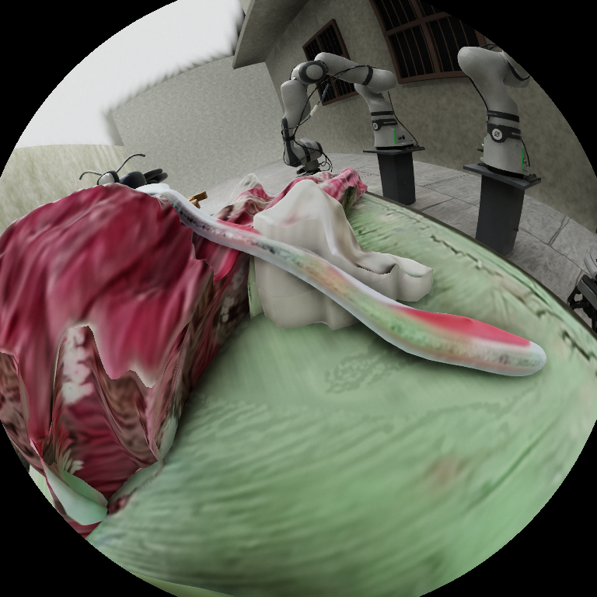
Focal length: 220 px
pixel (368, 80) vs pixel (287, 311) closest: pixel (287, 311)
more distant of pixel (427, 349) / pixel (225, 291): pixel (225, 291)
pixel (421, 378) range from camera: 48mm
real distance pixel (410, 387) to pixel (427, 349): 11mm
